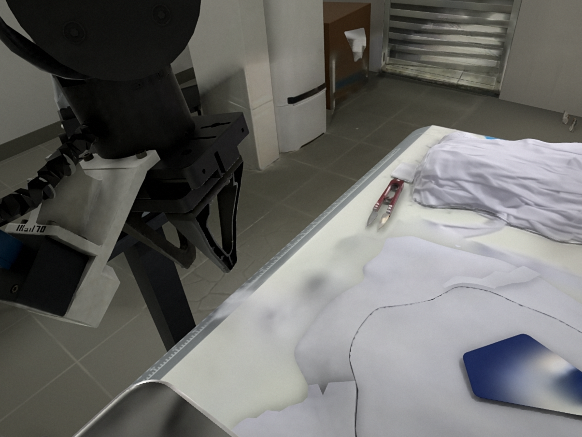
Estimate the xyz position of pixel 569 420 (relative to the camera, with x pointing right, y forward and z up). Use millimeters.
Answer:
(188, 282, -137)

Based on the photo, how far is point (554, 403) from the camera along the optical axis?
0.288 m

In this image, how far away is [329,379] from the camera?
32.9 cm

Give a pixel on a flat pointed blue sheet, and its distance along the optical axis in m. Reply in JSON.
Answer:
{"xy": [494, 372], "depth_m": 0.309}

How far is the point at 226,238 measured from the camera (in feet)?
0.929

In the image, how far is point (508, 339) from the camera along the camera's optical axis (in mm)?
332

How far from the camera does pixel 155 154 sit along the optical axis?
214 mm

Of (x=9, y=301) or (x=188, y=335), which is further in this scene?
(x=188, y=335)

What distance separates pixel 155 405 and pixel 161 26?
0.614 ft

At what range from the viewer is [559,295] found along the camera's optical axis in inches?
15.48

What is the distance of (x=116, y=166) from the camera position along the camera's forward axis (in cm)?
21.1

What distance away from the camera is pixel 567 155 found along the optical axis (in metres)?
0.514

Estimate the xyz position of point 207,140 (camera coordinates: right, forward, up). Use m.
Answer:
(-0.044, 0.222, 0.041)

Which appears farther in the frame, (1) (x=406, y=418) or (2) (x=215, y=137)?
(1) (x=406, y=418)

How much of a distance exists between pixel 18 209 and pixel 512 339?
0.344 m

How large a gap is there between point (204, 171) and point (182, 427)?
0.132 meters

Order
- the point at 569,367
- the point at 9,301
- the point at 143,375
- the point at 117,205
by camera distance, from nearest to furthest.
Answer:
1. the point at 9,301
2. the point at 117,205
3. the point at 569,367
4. the point at 143,375

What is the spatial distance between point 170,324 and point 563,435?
51.2 cm

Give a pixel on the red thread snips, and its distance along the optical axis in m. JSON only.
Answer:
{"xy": [393, 200], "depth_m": 0.524}
